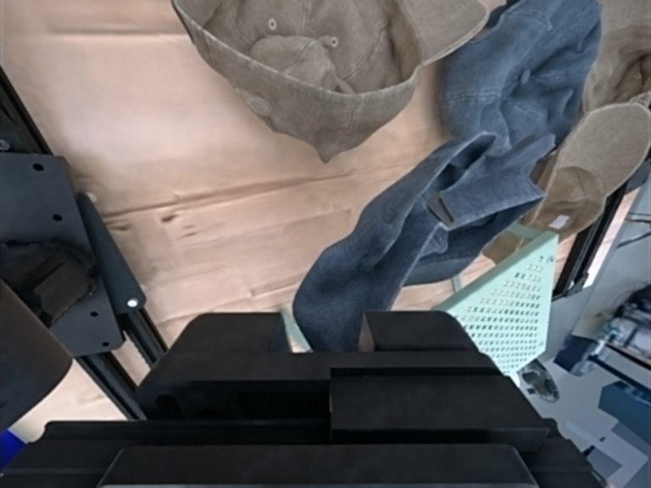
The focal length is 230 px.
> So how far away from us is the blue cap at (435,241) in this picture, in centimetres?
14.3 centimetres
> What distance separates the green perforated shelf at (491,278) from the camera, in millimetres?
228 millimetres
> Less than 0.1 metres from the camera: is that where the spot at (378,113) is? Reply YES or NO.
NO
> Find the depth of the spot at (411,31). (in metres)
0.222 metres
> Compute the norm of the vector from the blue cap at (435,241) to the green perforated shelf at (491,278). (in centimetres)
13.3 centimetres
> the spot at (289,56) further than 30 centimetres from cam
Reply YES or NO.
NO
